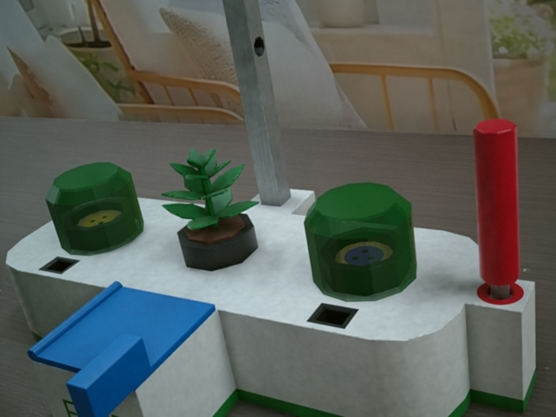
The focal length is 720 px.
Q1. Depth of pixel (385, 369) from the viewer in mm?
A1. 355 mm.

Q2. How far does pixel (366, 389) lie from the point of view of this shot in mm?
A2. 366 mm.

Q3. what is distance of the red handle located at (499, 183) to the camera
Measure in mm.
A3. 332 mm.

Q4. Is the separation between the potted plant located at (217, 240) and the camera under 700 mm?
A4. Yep.

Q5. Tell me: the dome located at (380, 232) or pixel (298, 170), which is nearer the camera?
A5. The dome located at (380, 232).

